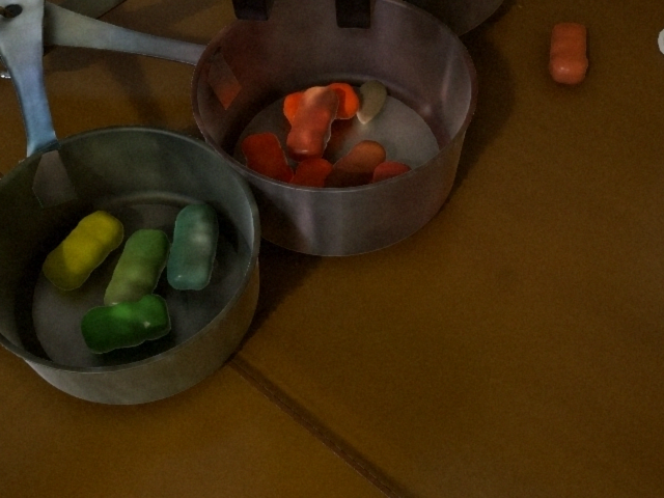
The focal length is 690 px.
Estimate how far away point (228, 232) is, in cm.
18.5
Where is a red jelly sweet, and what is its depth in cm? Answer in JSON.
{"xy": [314, 126], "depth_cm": 19.1}
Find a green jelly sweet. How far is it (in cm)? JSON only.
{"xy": [107, 328], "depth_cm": 16.2}
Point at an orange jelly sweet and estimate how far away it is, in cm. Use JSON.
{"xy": [574, 57], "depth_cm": 21.1}
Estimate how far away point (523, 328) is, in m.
0.17
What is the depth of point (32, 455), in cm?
15.6
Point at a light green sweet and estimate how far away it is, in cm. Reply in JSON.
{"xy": [148, 251], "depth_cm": 17.2}
